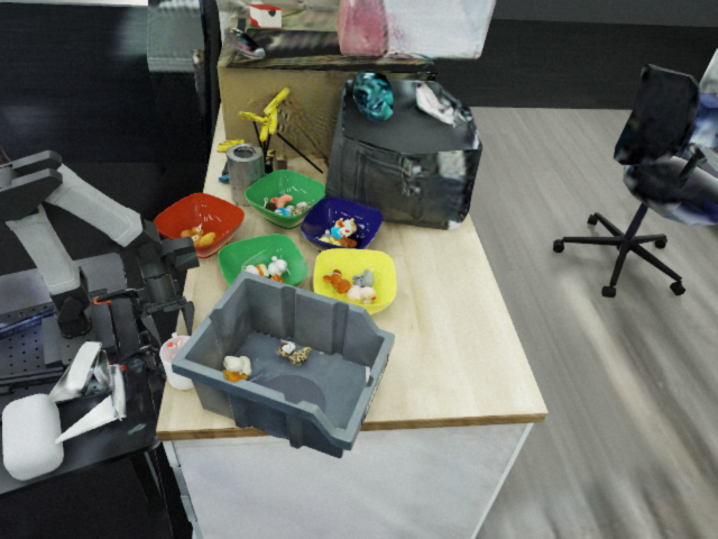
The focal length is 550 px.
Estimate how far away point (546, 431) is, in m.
2.15
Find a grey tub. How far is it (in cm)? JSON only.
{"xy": [342, 374], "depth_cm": 119.0}
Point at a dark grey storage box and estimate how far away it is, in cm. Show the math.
Pixel: (430, 168)
Edge pixels: (333, 138), (478, 163)
Size in pixels = sqrt((478 - 333)^2 + (163 - 138)^2) = 147 px
True size ≈ 39.2 cm
Depth = focal length * true size / size in pixels = 550 * 39.2 / 147 = 146.7 cm
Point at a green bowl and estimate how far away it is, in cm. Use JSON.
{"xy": [281, 182], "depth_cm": 165.1}
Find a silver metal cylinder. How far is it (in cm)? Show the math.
Pixel: (250, 165)
Edge pixels: (229, 175), (264, 173)
Size in pixels = sqrt((264 - 229)^2 + (175 - 173)^2) = 35 px
True size ≈ 10.1 cm
Depth = focal length * true size / size in pixels = 550 * 10.1 / 35 = 158.7 cm
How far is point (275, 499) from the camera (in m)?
1.38
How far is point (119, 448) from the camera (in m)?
1.07
